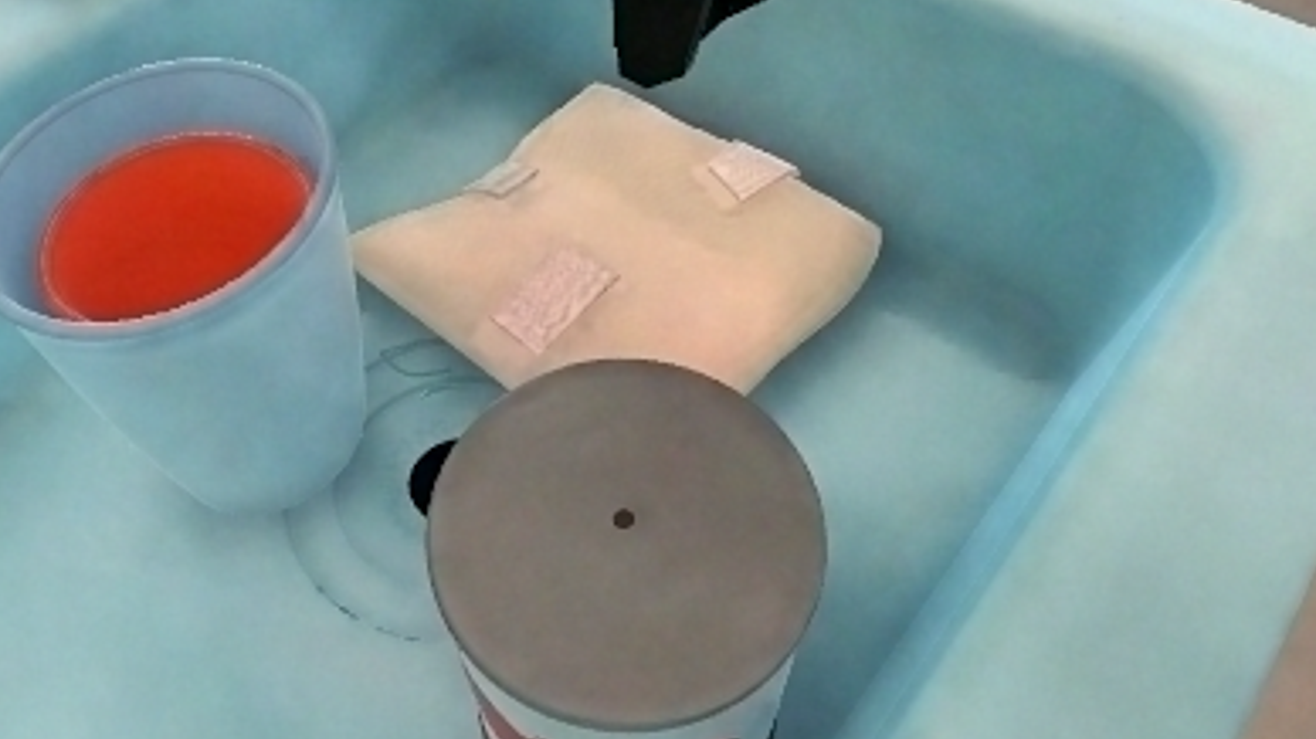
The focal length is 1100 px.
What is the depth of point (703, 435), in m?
0.13
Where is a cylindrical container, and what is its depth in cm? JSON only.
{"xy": [612, 533], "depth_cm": 12.5}
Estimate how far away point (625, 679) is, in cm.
11.5
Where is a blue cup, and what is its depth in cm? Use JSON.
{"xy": [249, 422], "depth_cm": 16.2}
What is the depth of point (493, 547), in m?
0.12
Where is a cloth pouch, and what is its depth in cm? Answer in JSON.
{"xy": [618, 194], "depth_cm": 21.6}
